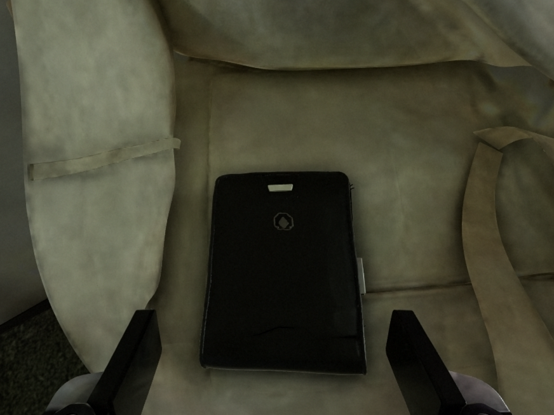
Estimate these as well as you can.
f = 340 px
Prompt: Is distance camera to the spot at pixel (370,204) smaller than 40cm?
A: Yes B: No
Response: A

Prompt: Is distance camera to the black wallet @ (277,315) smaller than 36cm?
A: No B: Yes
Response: B

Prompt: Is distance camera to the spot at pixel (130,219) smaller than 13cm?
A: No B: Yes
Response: A

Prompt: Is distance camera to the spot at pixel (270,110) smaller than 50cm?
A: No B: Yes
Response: B

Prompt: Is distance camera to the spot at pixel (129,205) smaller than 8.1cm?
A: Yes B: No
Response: B

